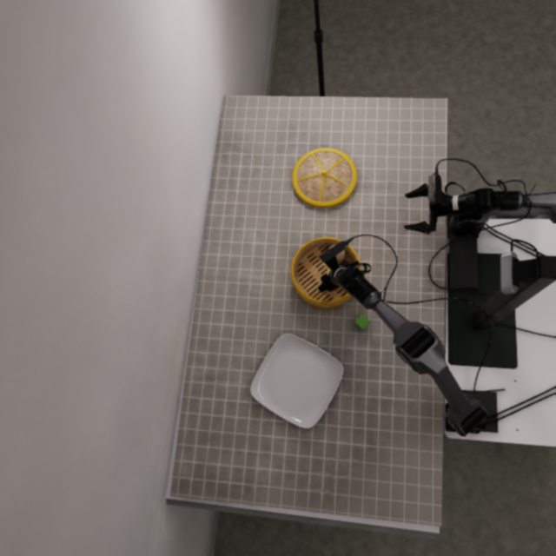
Guess how far the white square plate at (294, 377) is from the lens.
=> 1.62 m.
What's the camera depth reading for the spot at (353, 385)?
=> 1.60 m.
What's the z-distance of the bamboo steamer lid at (332, 177) from the camera?
=> 1.75 m.
How distant is the spot at (29, 427) from the spot at (106, 38)?
=> 0.75 m.
Which is farther away in this picture, the spot at (106, 38) or the spot at (218, 400)?
=> The spot at (218, 400).
What's the distance from my viewpoint to the spot at (165, 448)?
=> 1.56 m.
Compared to the spot at (97, 268), how much farther from the lens is the spot at (506, 512)?
=> 1.04 m.
Not the pixel distance, the real one: how far is the white square plate at (294, 377) from the bamboo steamer lid at (332, 177)?
=> 0.67 m.
